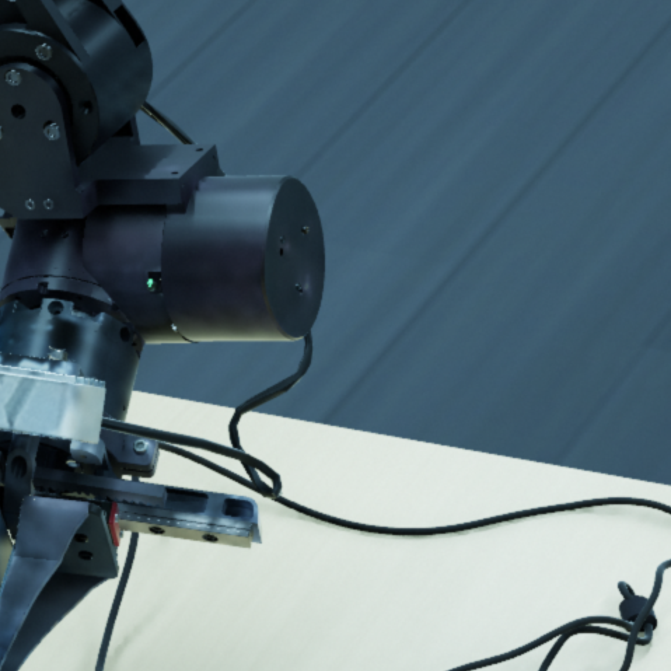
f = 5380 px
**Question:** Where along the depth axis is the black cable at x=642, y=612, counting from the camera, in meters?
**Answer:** I'd estimate 2.05 m.

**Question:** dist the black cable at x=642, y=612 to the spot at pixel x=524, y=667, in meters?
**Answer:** Approximately 0.05 m.

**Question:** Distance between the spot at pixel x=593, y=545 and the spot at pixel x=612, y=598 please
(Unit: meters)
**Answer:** The distance is about 0.05 m.

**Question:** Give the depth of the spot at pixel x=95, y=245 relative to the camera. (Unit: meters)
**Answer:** Its depth is about 1.98 m.

